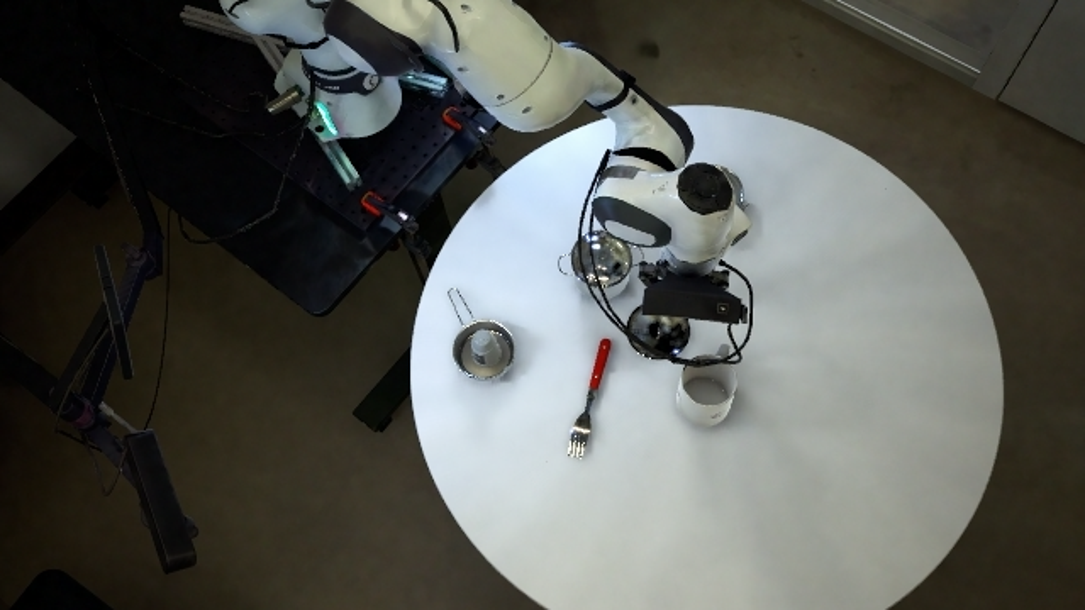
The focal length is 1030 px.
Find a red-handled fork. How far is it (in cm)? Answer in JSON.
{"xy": [600, 363], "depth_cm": 158.8}
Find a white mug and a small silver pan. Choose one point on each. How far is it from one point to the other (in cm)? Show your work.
White mug: at (714, 397), depth ≈ 156.4 cm
Small silver pan: at (461, 360), depth ≈ 161.7 cm
Offset across the image ≈ 39.2 cm
Depth offset = 161.7 - 156.4 = 5.3 cm
Total distance = sqrt(offset across the image^2 + depth offset^2) = sqrt(39.2^2 + 5.3^2) = 39.6 cm
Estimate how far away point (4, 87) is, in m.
2.334
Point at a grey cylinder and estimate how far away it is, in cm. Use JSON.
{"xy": [482, 341], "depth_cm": 154.8}
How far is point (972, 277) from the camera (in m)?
1.626
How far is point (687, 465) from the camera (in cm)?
153.1
